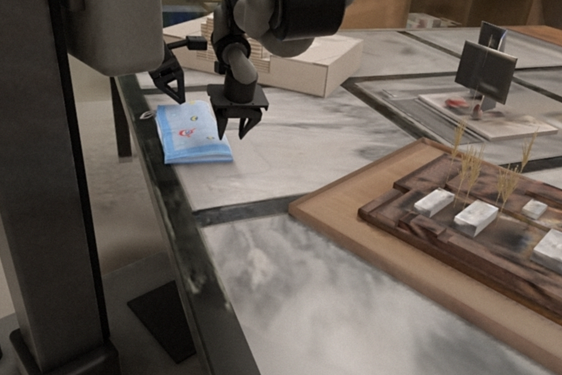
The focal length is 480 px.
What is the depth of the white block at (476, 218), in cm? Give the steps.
True size ≈ 4.0 cm
Edge pixels: (466, 207), (484, 227)
Size in the image = √((484 − 466)² + (227 − 207)²) = 27 px
Distance from the camera = focal length × true size / size in the image = 480 × 4.0 / 27 = 71.1 cm
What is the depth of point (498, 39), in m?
1.230
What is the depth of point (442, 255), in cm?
69.6
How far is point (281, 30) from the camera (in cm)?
48.7
